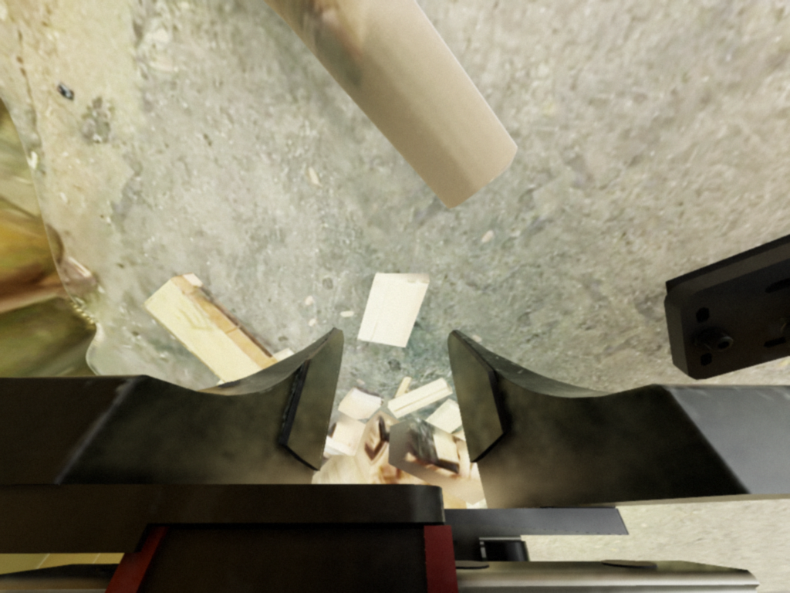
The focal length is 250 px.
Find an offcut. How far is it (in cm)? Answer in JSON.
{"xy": [409, 289], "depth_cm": 15.1}
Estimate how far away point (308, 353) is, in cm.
10.3
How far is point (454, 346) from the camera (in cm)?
13.3
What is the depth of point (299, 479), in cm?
9.2
